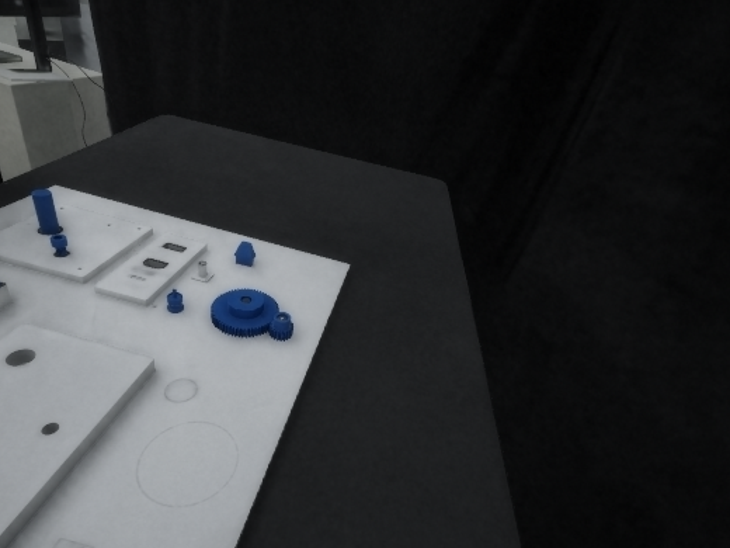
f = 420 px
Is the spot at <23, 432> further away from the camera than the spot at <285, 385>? No.
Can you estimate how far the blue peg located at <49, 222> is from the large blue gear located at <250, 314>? Approximately 236mm.
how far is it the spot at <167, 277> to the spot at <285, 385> Approximately 173mm.
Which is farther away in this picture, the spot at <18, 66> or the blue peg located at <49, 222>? The spot at <18, 66>.
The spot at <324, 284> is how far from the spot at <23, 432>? Approximately 286mm.
